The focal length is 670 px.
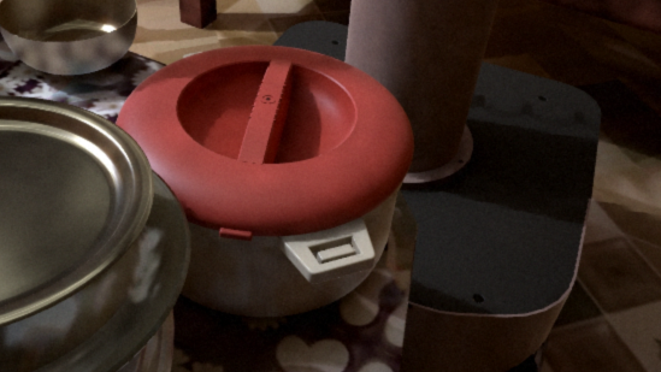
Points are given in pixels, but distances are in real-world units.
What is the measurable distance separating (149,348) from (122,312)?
4.2cm

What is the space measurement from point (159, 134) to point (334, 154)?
10.3 centimetres

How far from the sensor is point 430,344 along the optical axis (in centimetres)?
70.4

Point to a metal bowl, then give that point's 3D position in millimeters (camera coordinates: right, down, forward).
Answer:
[62, 31], at (-266, -153, 660)

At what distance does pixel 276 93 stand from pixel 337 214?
0.328ft

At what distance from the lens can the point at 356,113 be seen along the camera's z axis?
426mm

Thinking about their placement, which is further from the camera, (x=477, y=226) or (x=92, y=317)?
(x=477, y=226)

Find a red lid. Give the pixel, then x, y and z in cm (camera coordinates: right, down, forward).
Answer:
[337,133], at (0.5, -3.4, 43.4)

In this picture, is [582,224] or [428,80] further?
[582,224]

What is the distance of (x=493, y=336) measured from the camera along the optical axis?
0.692 metres

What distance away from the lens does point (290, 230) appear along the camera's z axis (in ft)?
1.193

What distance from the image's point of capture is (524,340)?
27.90 inches

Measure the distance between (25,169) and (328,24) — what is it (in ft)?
2.718

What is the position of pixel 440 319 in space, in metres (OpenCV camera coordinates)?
(0.110, 0.134, 0.675)

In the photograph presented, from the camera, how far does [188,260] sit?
1.020 ft

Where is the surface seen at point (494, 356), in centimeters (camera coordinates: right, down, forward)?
(17.5, 18.2, 71.9)

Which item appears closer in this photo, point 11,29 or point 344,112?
point 344,112

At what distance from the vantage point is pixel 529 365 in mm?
751

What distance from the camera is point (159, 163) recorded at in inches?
14.86
